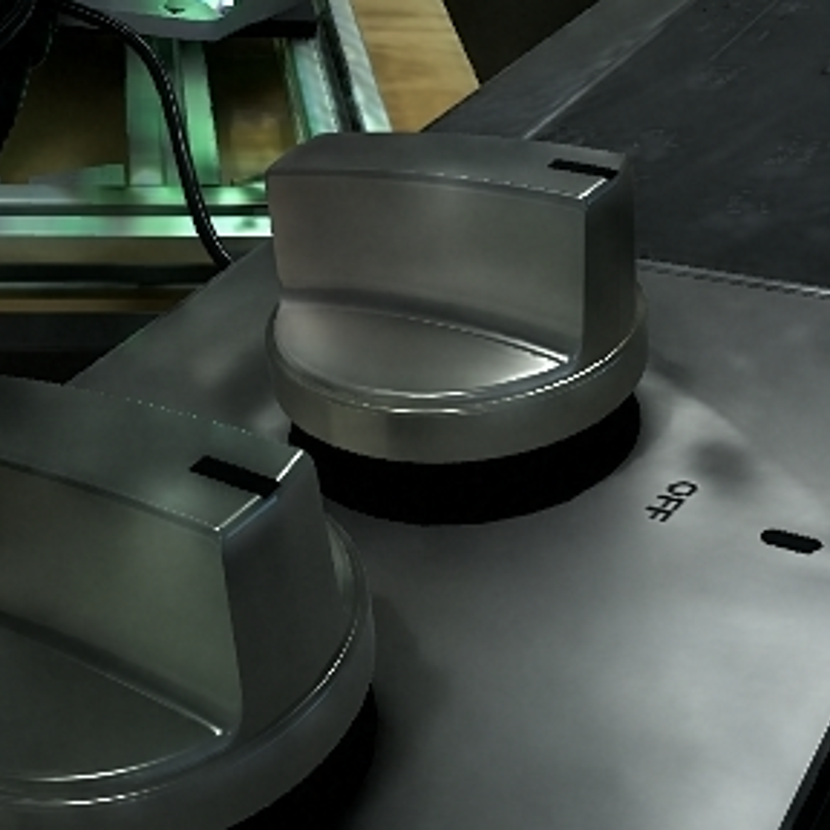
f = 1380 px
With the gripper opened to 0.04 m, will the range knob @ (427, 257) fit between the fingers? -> Nope
